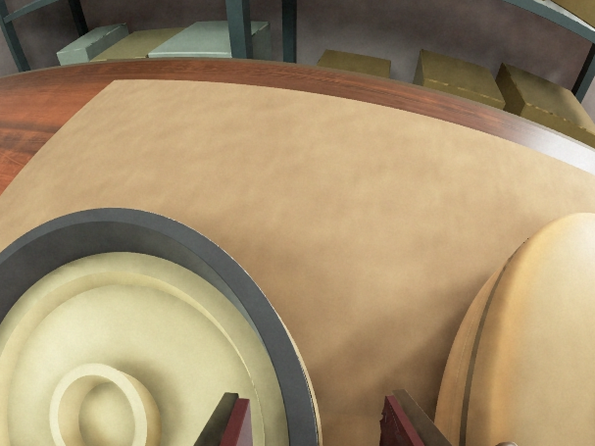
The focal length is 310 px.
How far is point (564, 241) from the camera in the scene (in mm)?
88

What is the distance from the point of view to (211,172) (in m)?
0.177

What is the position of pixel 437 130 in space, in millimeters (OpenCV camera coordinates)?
(101, -66, 205)

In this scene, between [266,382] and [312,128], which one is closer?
[266,382]

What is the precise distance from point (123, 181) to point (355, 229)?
0.140 meters

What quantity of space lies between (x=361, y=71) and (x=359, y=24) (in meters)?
0.164

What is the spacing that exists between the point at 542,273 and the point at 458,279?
0.178ft

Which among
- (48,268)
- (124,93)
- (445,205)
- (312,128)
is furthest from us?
(124,93)

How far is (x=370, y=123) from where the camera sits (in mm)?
207

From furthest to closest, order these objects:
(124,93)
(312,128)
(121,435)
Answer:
(124,93) > (312,128) > (121,435)

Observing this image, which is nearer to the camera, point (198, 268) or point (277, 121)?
point (198, 268)

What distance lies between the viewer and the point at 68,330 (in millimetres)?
108

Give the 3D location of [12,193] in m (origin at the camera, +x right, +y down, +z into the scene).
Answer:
(-0.219, -0.022, 0.170)

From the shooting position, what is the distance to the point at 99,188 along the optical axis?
17.0cm

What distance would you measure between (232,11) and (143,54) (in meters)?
0.344

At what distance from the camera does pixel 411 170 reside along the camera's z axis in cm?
17.9

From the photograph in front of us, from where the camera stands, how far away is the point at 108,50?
0.695m

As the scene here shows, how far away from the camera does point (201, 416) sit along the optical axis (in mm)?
94

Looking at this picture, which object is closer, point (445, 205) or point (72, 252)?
point (72, 252)

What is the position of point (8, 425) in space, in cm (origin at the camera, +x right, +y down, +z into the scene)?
(-12.8, 9.0, 7.5)

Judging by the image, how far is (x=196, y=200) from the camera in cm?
16.3

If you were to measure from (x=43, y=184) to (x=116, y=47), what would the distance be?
2.591 ft

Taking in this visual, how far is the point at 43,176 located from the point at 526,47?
0.948m
